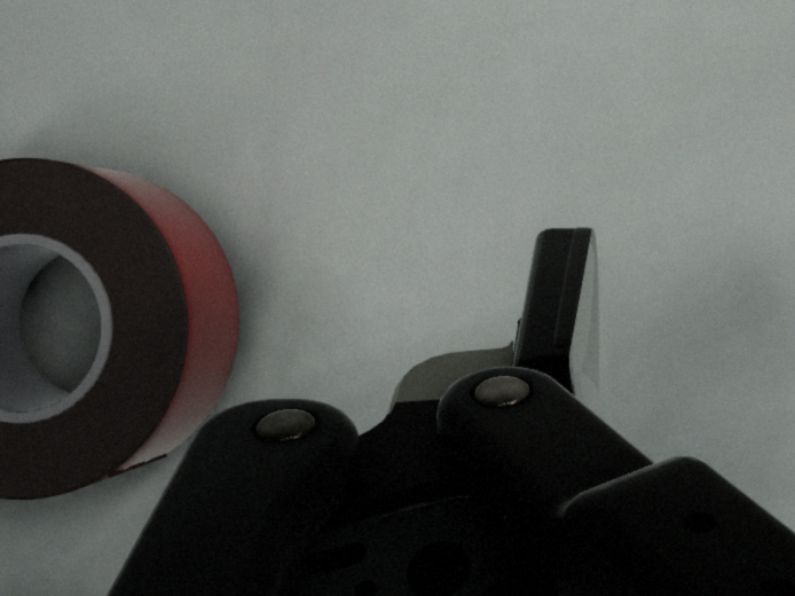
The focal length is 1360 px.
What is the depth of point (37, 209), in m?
0.210
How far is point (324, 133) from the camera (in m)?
0.236
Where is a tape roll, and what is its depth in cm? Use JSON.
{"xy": [150, 321], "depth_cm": 20.8}
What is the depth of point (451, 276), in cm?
23.3
